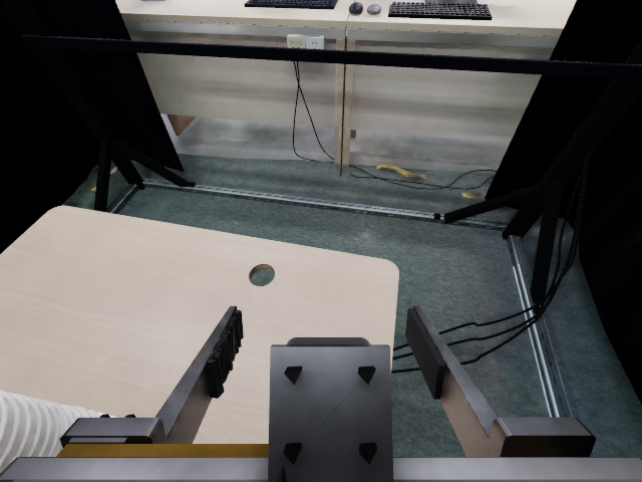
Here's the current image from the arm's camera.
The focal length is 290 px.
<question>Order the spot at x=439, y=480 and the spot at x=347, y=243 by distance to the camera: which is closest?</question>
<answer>spot at x=439, y=480</answer>
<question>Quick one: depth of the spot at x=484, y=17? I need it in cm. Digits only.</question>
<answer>116.6</answer>
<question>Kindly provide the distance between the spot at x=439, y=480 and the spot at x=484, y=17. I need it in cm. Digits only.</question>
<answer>157.0</answer>
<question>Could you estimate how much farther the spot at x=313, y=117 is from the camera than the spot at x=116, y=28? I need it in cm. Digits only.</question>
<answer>44.6</answer>
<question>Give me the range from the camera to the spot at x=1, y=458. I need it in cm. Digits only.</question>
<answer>22.7</answer>
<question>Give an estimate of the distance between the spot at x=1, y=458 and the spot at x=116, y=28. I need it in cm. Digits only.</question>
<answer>145.4</answer>
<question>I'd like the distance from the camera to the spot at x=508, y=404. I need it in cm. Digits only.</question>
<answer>106.9</answer>
